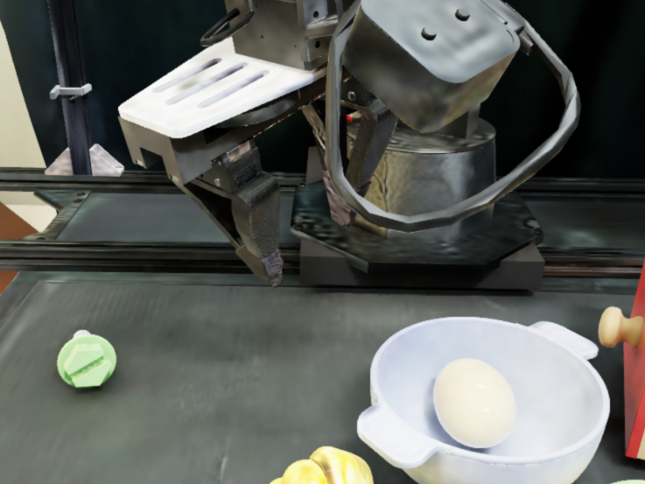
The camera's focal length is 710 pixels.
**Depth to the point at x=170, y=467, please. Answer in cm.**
38.2

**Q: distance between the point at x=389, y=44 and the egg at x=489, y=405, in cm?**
21.2

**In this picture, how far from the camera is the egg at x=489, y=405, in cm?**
37.0

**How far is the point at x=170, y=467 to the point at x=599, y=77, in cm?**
55.4

